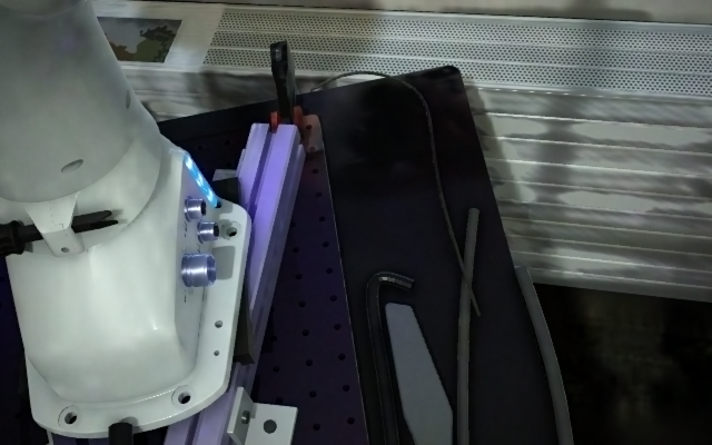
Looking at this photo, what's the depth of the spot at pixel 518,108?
37.4 inches

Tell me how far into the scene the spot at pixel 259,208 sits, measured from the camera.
25.9 inches

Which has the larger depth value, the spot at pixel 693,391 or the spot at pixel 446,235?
the spot at pixel 693,391

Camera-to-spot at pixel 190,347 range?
22.0 inches

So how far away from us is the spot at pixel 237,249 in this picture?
24.2 inches

